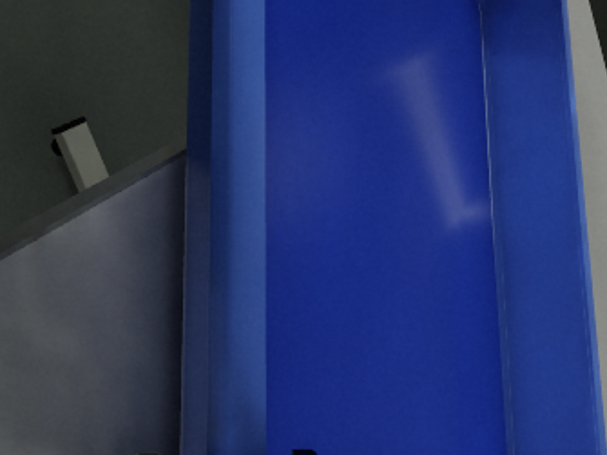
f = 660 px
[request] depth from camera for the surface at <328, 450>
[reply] 10.4 in.
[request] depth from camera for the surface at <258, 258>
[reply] 6.9 in.
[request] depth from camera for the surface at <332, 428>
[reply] 10.5 in.
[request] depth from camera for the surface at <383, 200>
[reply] 12.2 in.
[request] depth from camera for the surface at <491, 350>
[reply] 15.3 in.
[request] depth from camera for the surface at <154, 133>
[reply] 46.6 in.
